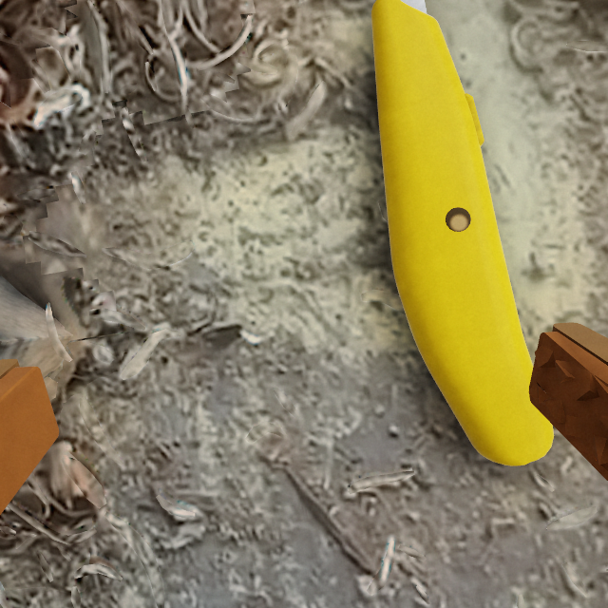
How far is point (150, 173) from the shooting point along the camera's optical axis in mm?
146

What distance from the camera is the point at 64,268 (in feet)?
0.484

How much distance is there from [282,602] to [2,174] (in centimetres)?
17.1

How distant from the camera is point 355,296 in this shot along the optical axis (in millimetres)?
138

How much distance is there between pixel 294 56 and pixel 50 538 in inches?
7.03

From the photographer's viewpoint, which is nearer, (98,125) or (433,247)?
(433,247)

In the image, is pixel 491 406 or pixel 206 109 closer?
pixel 491 406

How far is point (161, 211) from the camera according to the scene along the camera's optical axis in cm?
14.5

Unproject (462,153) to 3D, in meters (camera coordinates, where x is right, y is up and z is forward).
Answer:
(0.045, 0.043, 0.120)

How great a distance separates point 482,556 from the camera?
0.131m

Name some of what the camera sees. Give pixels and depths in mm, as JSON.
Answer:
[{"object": "wood shavings", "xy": [164, 80], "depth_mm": 141}, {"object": "yellow utility knife", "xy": [461, 253], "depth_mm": 118}]

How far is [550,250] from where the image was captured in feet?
0.435

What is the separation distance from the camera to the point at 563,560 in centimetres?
12.8

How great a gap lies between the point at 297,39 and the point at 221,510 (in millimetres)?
160

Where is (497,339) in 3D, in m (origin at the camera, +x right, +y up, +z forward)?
(0.053, -0.010, 0.116)

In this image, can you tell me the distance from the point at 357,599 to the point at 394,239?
0.114 metres

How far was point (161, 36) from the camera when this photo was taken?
0.141 metres
